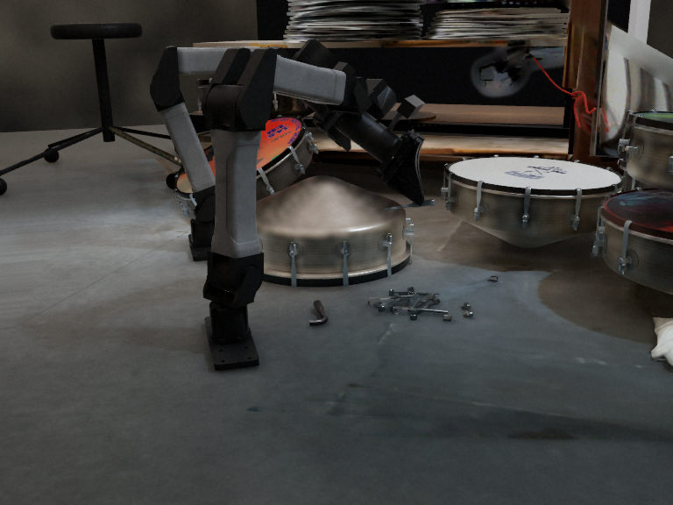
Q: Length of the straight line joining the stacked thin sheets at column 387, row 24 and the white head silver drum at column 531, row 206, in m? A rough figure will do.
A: approximately 0.8 m
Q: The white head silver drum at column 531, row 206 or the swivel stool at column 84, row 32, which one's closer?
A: the white head silver drum
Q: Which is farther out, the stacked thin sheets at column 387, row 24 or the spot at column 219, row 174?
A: the stacked thin sheets at column 387, row 24
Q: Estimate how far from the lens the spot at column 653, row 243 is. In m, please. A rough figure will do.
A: approximately 1.2 m
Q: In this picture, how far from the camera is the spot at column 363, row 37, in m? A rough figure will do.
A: approximately 2.0 m
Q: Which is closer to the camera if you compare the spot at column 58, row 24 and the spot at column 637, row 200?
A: the spot at column 637, row 200
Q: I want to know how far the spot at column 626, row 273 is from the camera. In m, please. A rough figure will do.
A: approximately 1.2 m
